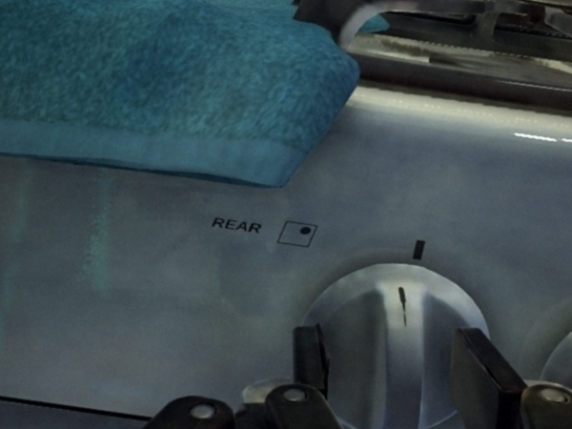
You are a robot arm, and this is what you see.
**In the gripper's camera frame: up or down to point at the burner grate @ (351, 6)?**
Up

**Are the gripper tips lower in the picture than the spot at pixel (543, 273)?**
Yes

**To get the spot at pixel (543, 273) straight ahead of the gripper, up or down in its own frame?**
Up

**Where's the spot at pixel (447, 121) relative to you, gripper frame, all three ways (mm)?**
Right: 21 mm, up: 64 mm, forward: 25 mm

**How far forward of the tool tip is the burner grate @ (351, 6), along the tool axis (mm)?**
89 mm

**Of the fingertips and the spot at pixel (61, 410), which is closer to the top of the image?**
The fingertips

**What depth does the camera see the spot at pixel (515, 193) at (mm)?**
183 mm

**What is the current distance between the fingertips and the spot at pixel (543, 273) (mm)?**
59 mm

